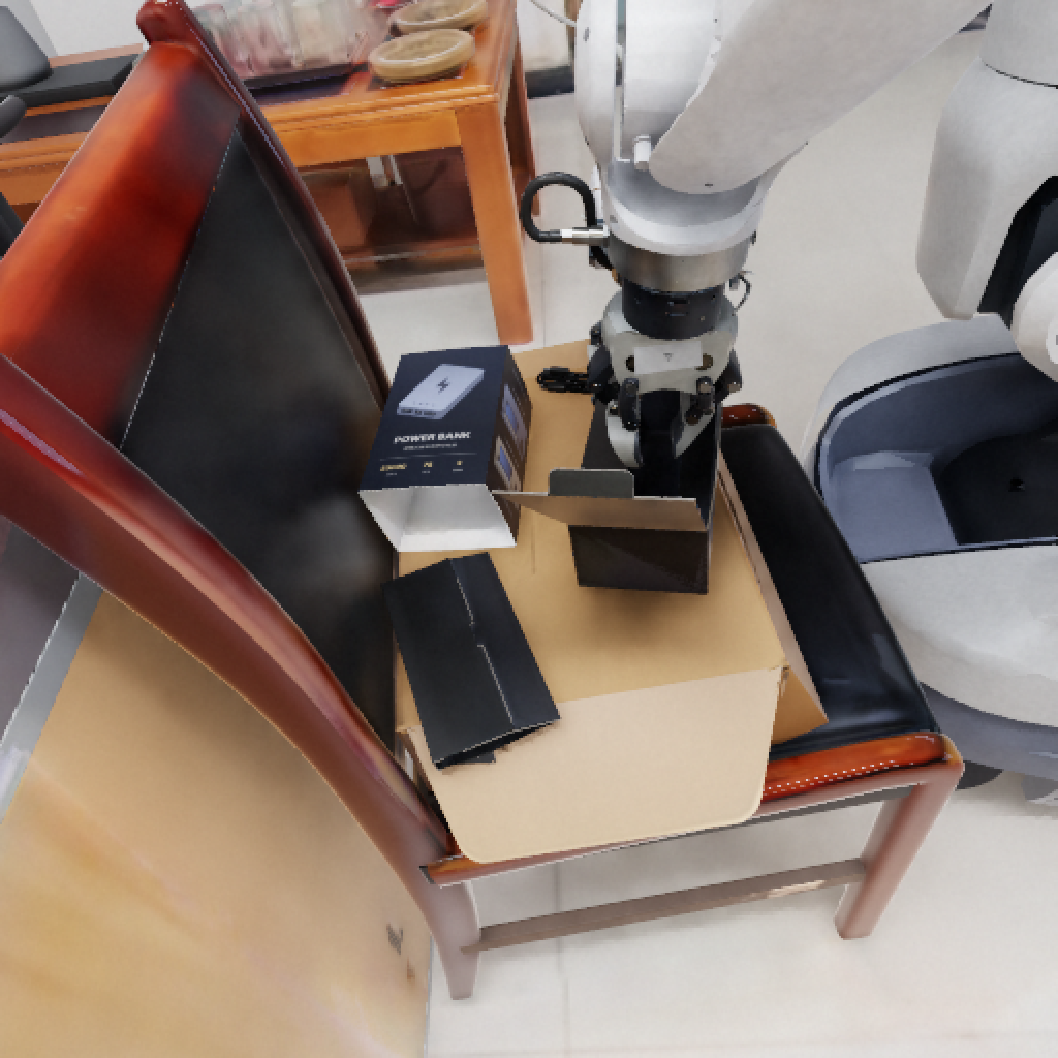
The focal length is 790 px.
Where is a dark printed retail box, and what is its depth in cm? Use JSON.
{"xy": [416, 463], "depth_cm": 60.3}
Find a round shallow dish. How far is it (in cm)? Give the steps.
Location: (422, 50)
Edges: (368, 65), (475, 47)
Span in the image = sqrt((475 - 368)^2 + (65 - 47)^2) = 109 px
Actual span ≈ 20.0 cm
Depth = focal length * actual span / span in the image = 790 * 20.0 / 109 = 145.0 cm
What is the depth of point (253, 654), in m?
0.368
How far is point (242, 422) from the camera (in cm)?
43.7
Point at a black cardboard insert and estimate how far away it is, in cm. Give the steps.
Location: (439, 610)
Edges: (409, 684), (526, 639)
Span in the image = sqrt((526 - 409)^2 + (684 - 639)^2) = 125 px
Actual span ≈ 8.8 cm
Depth = focal length * actual span / span in the image = 790 * 8.8 / 125 = 55.6 cm
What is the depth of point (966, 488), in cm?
100.5
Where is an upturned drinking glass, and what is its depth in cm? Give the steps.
Location: (323, 25)
Edges: (297, 38), (338, 26)
Span in the image = sqrt((338 - 297)^2 + (38 - 26)^2) = 43 px
Actual span ≈ 8.1 cm
Depth = focal length * actual span / span in the image = 790 * 8.1 / 43 = 148.8 cm
